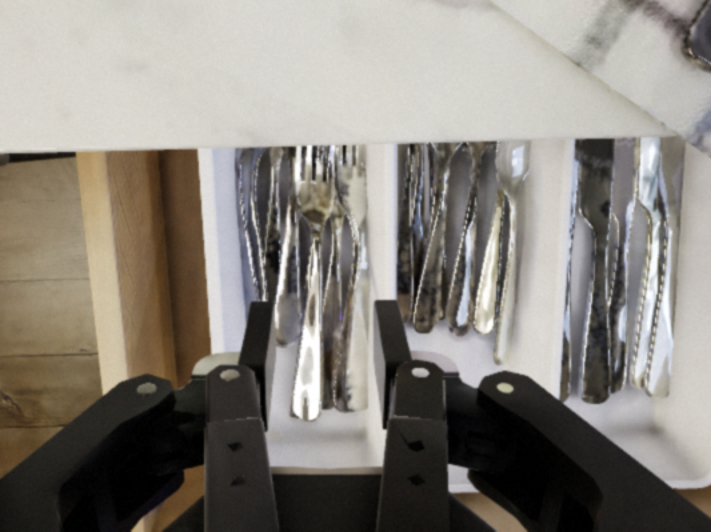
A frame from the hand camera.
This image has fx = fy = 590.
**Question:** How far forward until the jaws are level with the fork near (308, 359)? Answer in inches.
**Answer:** I'd say 5.9 inches.

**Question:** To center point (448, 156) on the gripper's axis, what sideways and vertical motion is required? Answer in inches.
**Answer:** The alignment correction needed for point (448, 156) in the gripper's own frame is 2.8 inches to the right and 0.7 inches up.

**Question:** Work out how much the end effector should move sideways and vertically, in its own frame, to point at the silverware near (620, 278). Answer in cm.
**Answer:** Move the gripper 18.2 centimetres to the right and 5.8 centimetres down.

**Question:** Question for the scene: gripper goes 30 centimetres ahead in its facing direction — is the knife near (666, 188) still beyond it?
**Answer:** No.

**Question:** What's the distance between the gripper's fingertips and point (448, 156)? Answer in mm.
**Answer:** About 180 millimetres.

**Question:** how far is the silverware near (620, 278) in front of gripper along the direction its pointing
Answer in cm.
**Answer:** 16.4 centimetres.

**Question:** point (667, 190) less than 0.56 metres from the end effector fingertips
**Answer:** Yes.

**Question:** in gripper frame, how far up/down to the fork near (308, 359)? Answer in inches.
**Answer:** It's 4.2 inches down in the gripper's frame.

